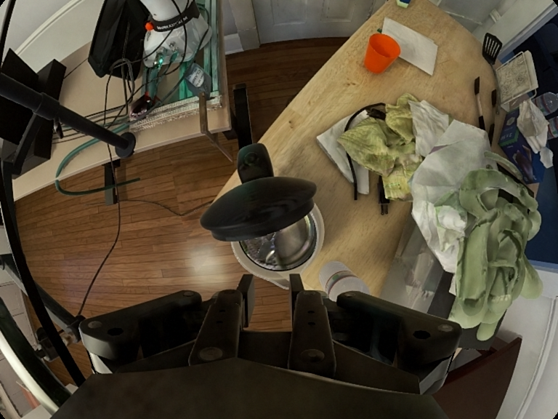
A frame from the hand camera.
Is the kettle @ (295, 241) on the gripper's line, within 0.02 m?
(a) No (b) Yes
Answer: a
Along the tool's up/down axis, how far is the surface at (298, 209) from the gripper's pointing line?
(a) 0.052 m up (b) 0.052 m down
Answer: a
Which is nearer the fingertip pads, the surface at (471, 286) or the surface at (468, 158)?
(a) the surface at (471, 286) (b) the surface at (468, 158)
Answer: a
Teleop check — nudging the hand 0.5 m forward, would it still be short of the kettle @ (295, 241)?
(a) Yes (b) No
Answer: b
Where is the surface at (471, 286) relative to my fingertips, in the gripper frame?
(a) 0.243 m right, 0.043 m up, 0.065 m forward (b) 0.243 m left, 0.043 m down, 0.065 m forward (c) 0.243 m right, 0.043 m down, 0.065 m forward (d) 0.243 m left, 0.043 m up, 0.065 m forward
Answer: c
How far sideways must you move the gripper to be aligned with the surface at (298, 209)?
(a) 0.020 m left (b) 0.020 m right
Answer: b
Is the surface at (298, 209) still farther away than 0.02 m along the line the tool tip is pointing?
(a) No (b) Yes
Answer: b
